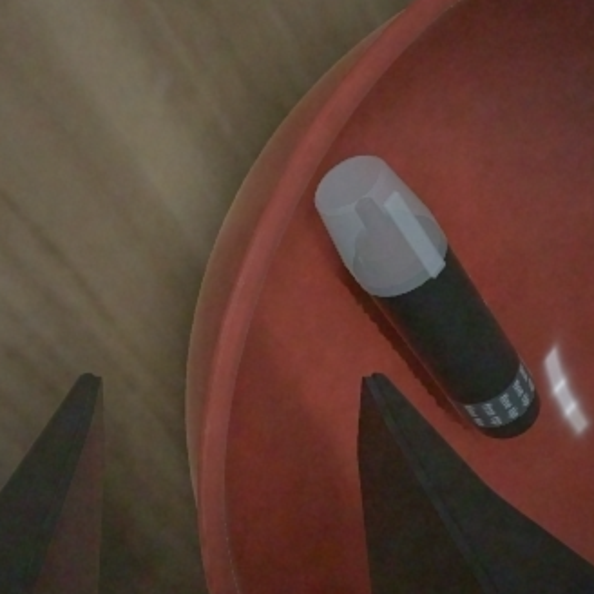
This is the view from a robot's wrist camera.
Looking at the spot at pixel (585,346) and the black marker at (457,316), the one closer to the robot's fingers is the black marker at (457,316).
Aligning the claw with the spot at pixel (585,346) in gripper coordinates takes 9.8 cm to the right and 3.5 cm down.
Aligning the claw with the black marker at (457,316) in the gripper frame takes 5.0 cm to the right and 1.1 cm down.
